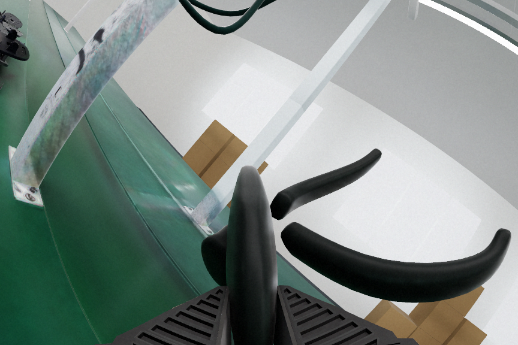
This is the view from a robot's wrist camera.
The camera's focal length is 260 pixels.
Give me the fingertip distance to the white post located at (89, 76). Measure in cm. The fingertips are 27.5 cm from the white post located at (89, 76).
